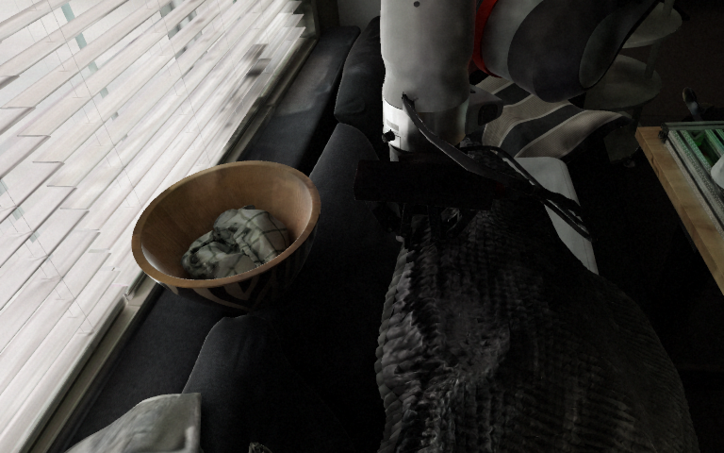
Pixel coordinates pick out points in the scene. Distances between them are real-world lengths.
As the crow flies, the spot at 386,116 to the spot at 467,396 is 0.284 metres.
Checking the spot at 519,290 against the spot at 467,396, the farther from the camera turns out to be the spot at 519,290.
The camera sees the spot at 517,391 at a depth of 0.514 metres.
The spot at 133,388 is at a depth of 0.801 metres.
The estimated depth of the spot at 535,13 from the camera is 0.442 metres.
